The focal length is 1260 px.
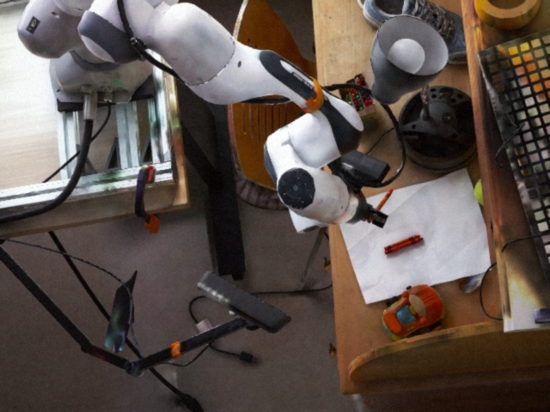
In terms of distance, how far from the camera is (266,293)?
3266 mm

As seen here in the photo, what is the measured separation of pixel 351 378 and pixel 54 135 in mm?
833

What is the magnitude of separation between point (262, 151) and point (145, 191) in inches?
10.61

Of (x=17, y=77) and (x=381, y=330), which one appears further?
(x=17, y=77)

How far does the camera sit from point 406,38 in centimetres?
214.0

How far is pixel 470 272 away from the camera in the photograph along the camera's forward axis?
2.440m

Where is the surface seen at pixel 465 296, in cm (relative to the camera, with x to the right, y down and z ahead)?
(36.9, 17.6, 244.6)

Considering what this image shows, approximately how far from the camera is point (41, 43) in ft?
7.497

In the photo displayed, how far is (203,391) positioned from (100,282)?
1.354 ft

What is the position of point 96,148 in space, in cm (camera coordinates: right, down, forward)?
(-37.7, -12.1, 266.5)

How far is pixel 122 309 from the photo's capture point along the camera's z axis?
2605 millimetres

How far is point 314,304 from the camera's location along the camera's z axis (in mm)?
3242

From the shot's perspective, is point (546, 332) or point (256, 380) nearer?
point (546, 332)

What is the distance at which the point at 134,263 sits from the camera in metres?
3.357

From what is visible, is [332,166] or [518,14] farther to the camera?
[332,166]

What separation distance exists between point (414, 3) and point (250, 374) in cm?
113.6

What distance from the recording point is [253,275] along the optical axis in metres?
3.291
